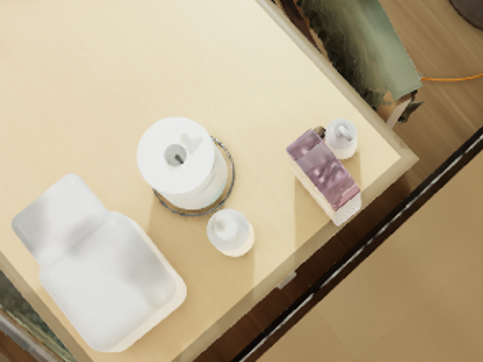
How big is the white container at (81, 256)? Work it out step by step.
True span ≈ 31.6 cm
Edges: (42, 194), (148, 329)
Span in pixels = √((148 − 42)² + (329 − 194)²) = 172 px
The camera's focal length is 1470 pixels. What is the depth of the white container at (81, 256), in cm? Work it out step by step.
Depth = focal length × true span ÷ span in pixels = 1470 × 31.6 ÷ 172 = 270.1 cm
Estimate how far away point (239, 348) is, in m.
3.612
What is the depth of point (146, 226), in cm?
290.7
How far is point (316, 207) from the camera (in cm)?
286.6
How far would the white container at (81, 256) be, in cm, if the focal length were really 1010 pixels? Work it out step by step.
Depth = focal length × true span ÷ span in pixels = 1010 × 31.6 ÷ 172 = 185.6 cm
